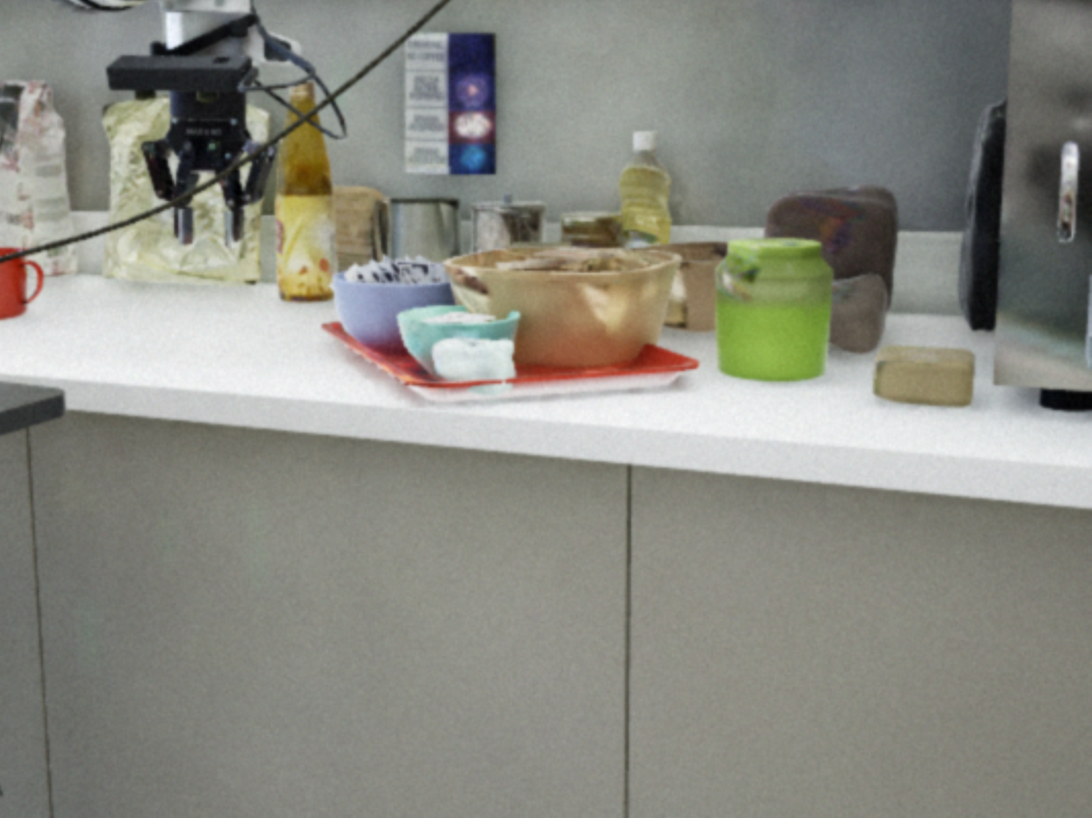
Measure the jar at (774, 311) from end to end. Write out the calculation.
True size ≈ 13.0 cm
Edge pixels: (774, 238), (774, 381)
Apparent size = 381 − 238 = 143 px
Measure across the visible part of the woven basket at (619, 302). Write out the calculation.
True size ≈ 19.0 cm
Edge pixels: (465, 308), (665, 308)
Apparent size = 665 − 465 = 200 px
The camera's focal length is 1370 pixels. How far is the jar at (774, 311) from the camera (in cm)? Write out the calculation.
Distance = focal length × true size / apparent size = 1370 × 13.0 / 143 = 124.5 cm
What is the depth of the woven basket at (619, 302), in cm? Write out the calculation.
Distance = focal length × true size / apparent size = 1370 × 19.0 / 200 = 130.2 cm
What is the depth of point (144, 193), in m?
1.941
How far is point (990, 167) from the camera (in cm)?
137.2
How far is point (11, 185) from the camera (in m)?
1.942
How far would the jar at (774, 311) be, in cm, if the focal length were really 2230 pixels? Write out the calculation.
Distance = focal length × true size / apparent size = 2230 × 13.0 / 143 = 202.7 cm
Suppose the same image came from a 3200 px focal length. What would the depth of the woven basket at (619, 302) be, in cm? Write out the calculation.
Distance = focal length × true size / apparent size = 3200 × 19.0 / 200 = 304.0 cm
